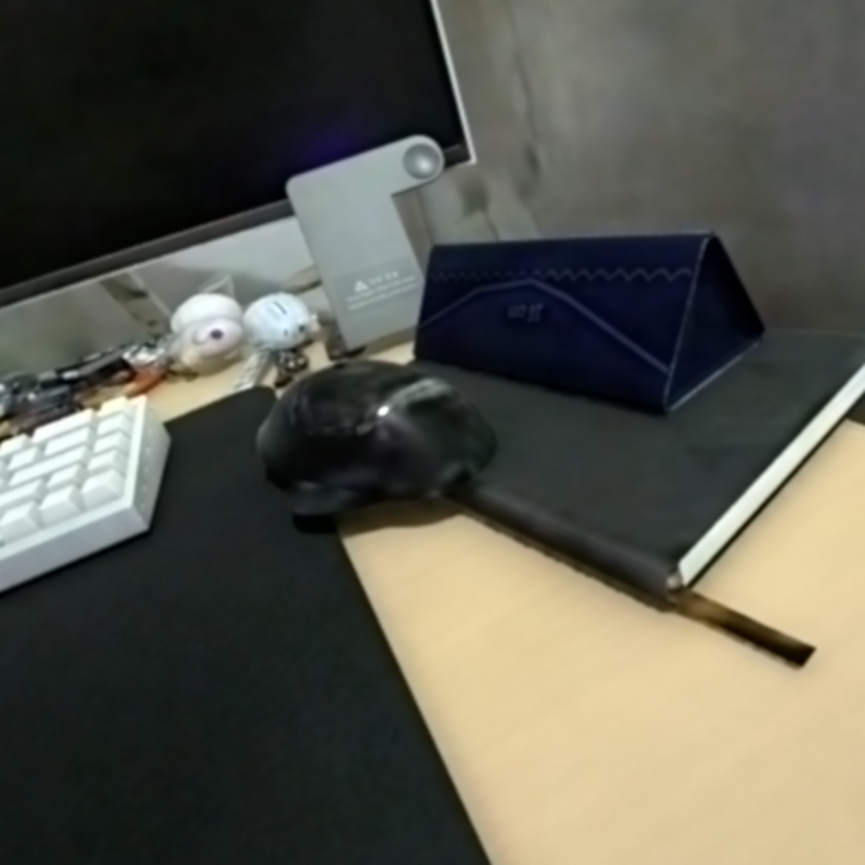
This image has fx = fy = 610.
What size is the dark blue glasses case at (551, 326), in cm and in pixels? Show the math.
True size ≈ 17.4 cm
Opposite edges: (415, 332), (762, 319)
Size in the image = √((762 − 415)² + (332 − 319)²) = 347 px
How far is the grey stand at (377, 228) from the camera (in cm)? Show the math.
True size ≈ 13.1 cm
Opposite edges: (360, 155), (401, 331)
Size in the image = √((401 − 360)² + (331 − 155)²) = 181 px
Distance from the camera = focal length × true size ÷ size in the image = 610 × 13.1 ÷ 181 = 44.1 cm
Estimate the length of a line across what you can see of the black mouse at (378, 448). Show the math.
True size ≈ 6.0 cm
Opposite edges: (363, 359), (387, 501)
Size in the image = √((387 − 363)² + (501 − 359)²) = 144 px
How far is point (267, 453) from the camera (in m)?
0.279
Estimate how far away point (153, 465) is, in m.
0.333
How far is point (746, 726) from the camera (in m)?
0.136
